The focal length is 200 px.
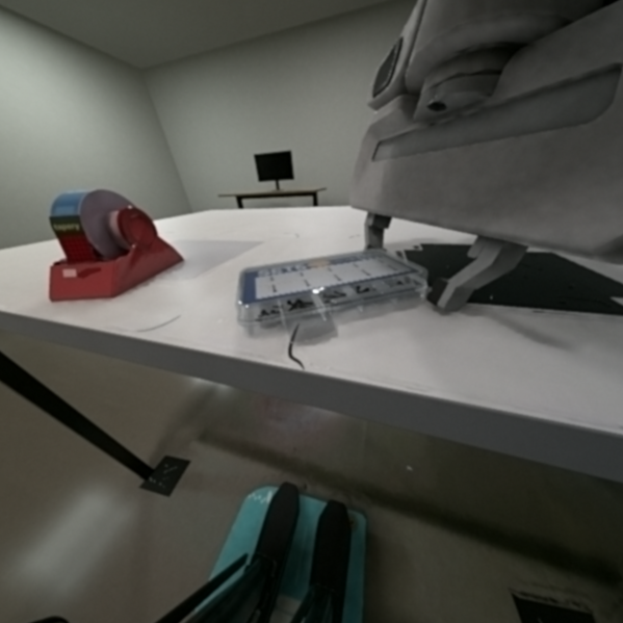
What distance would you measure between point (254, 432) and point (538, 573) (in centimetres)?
84.3

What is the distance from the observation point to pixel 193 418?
2.818ft

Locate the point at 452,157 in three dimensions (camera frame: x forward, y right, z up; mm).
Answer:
(103, 80, 87)

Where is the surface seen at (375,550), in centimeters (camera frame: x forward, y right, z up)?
(51.6, 17.2, -61.8)

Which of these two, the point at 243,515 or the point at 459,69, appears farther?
the point at 243,515

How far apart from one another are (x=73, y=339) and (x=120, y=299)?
4.2 centimetres

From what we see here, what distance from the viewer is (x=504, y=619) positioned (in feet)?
1.378

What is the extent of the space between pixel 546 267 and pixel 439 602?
0.753m

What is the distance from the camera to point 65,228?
0.565 feet

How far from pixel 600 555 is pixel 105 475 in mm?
1441

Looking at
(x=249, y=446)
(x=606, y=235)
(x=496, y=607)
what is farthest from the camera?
(x=249, y=446)

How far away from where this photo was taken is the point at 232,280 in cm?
19.5

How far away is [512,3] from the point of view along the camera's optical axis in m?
0.068

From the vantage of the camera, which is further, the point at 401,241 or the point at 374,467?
the point at 374,467

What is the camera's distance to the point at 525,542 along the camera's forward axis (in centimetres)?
49.7

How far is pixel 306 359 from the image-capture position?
0.335 feet

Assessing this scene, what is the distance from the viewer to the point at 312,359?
0.102 metres
